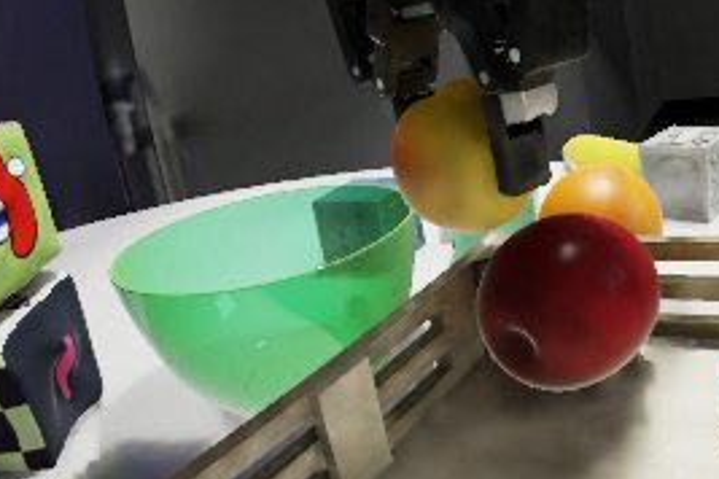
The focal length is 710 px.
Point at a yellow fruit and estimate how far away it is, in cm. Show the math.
Position in the image: (448, 157)
Opposite edges: (422, 99), (486, 231)
Apparent size = √((486 − 422)² + (231 − 99)²) = 147 px
Physical size ≈ 5.5 cm
Depth = focal length × physical size ÷ apparent size = 710 × 5.5 ÷ 147 = 26.6 cm
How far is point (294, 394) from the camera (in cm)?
23.5
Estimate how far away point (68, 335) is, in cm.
31.9
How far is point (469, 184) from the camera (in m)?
0.251
